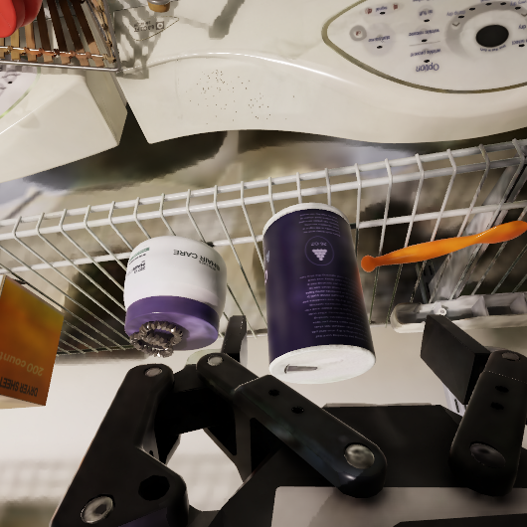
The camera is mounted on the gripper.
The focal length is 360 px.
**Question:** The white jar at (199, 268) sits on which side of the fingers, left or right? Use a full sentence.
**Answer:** With respect to the fingers, the white jar at (199, 268) is located on the left.

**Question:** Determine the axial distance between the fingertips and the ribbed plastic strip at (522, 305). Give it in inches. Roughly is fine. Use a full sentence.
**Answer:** The approach-axis offset between the TCP and the ribbed plastic strip at (522, 305) is 11 in.

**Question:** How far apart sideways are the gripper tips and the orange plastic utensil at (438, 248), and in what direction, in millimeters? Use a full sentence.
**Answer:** Taken left-right from the claw, the orange plastic utensil at (438, 248) is located 144 mm right.

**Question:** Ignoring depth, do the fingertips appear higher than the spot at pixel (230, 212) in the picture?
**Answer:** No.

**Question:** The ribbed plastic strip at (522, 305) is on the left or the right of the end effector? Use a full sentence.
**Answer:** In this image, the ribbed plastic strip at (522, 305) sits on the gripper's right.

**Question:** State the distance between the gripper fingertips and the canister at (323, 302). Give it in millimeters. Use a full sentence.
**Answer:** The distance separating the canister at (323, 302) from the fingertips is 101 mm.

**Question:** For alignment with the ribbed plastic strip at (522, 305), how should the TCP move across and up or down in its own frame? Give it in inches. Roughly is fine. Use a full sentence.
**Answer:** The alignment correction needed for the ribbed plastic strip at (522, 305) in the gripper's own frame is 12 in right and 4 in down.

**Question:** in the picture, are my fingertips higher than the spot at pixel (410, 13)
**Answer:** No.

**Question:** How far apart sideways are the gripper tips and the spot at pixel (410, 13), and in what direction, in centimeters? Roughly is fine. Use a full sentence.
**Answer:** The left-right offset of the spot at pixel (410, 13) with respect to the end effector is 14 cm right.

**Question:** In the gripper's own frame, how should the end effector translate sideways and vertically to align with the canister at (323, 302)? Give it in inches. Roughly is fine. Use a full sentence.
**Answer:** The in-plane displacement from the gripper axis to the canister at (323, 302) amounts to 1 in right and 1 in down.

